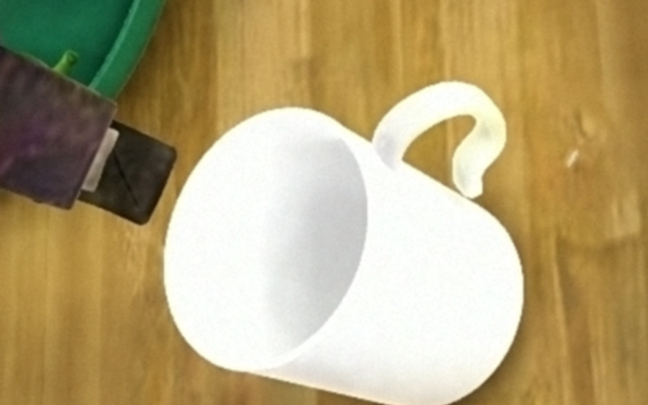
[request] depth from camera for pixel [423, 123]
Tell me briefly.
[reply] Around 451 millimetres.
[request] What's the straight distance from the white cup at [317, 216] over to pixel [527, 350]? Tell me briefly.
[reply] 74 millimetres
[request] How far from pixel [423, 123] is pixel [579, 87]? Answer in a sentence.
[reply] That's roughly 80 millimetres.
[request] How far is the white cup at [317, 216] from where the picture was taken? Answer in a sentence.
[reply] The white cup at [317, 216] sits about 516 millimetres away.
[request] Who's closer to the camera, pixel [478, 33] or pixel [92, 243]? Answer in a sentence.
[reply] Pixel [478, 33] is in front.
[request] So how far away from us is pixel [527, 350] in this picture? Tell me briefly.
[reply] 499 millimetres, roughly.
